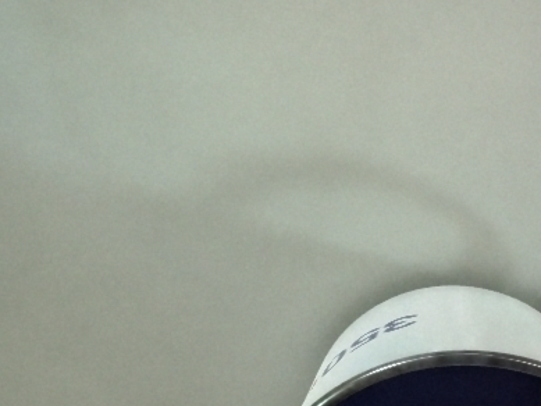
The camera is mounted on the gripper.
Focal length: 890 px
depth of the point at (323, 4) 26.0 cm.
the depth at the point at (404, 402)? 27.0 cm.
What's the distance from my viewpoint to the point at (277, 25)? 26.3 cm.
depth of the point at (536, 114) 25.5 cm.
